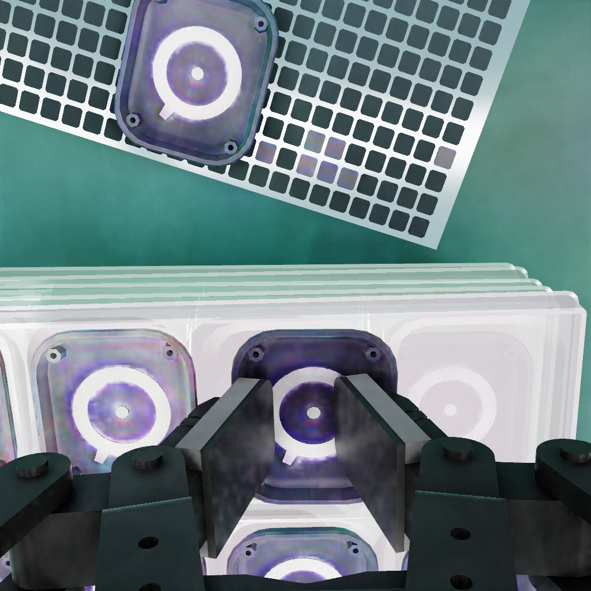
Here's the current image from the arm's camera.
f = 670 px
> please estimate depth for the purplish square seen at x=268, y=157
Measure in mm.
181 mm
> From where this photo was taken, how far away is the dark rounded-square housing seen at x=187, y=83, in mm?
175 mm
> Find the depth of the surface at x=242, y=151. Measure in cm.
17.5 cm
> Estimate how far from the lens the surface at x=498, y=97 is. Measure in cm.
18.0 cm
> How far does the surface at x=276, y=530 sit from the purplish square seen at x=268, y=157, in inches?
3.8 in
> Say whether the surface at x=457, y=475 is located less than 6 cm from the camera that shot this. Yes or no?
No
